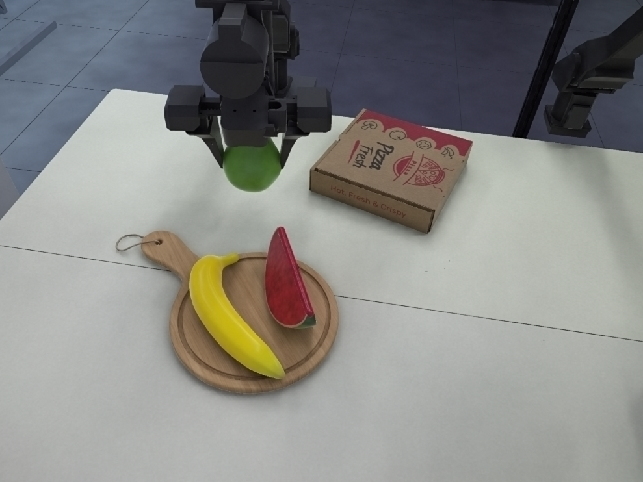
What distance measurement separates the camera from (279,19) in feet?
2.520

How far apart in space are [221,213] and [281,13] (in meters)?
0.313

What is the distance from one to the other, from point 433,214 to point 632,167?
0.385 m

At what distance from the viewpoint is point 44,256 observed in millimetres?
654

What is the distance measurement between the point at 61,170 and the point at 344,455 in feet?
1.891

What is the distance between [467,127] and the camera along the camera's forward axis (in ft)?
7.562

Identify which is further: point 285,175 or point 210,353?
point 285,175

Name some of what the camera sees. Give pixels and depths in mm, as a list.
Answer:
- yellow banana (235,344): 529 mm
- brown pizza box (417,158): 755 mm
- red watermelon slice (290,310): 546 mm

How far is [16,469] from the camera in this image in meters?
0.475

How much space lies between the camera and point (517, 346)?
1.938ft

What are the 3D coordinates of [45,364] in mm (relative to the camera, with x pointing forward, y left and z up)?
(550, 289, -130)

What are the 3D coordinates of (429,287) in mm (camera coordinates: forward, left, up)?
(645, -132, -57)

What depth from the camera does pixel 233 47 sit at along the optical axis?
45.3cm

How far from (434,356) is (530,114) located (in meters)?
1.399

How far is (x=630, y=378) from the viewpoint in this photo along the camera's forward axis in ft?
1.865

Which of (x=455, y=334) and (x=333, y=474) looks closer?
(x=333, y=474)

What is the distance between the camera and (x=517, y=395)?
0.548 metres

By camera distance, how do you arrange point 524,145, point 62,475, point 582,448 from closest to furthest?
point 62,475
point 582,448
point 524,145
